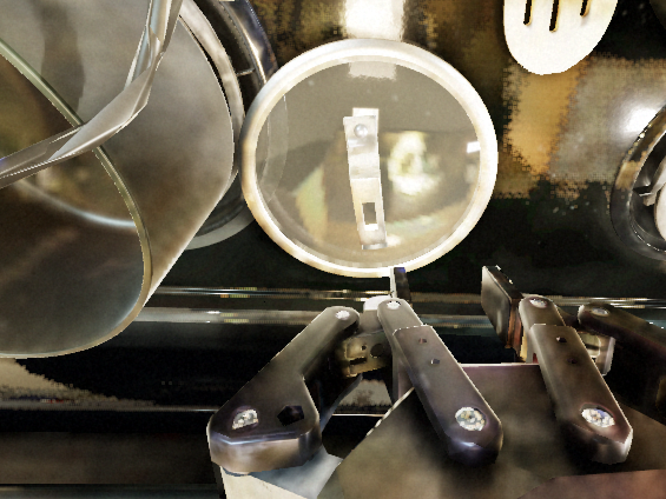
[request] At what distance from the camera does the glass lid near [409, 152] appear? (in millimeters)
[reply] Around 206mm.
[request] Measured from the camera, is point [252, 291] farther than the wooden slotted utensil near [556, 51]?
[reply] Yes.
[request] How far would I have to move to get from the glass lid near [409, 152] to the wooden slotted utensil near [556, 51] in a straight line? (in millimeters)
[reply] It comes to 98mm.
